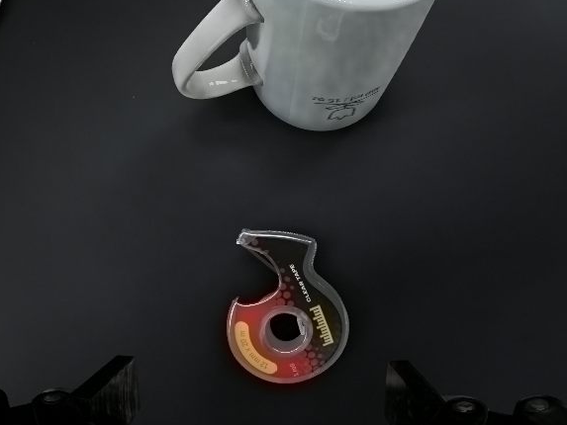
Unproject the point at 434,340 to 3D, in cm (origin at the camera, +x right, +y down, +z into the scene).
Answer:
(9.6, 8.1, 22.7)

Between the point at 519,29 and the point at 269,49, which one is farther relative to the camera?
the point at 519,29

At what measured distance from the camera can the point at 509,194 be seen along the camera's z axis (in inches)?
9.01

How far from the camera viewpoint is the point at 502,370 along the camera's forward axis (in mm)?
227

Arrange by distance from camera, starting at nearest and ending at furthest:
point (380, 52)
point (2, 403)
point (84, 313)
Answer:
point (2, 403)
point (380, 52)
point (84, 313)

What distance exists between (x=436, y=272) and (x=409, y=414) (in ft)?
0.474

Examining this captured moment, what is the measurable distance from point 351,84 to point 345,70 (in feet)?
0.049

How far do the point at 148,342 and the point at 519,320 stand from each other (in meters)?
0.245

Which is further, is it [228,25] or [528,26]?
[528,26]

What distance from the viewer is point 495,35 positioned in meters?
0.231

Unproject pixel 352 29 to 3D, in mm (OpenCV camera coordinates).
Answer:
(22, -57, 111)

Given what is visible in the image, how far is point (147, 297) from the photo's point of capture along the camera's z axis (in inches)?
8.90

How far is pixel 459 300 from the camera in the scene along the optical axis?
0.747ft

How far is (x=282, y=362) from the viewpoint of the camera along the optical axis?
0.211 m

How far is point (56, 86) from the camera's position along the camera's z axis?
22.7 centimetres

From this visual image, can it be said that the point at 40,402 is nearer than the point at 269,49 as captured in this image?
Yes

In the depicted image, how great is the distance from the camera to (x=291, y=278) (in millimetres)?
211

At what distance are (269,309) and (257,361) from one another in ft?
0.103

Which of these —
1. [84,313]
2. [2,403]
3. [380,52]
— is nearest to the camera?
[2,403]

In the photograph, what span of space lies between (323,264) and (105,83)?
0.180 meters

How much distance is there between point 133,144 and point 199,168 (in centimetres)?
4.6

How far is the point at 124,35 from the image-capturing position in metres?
0.228

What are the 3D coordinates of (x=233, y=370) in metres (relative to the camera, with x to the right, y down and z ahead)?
(-0.031, 0.097, 0.226)
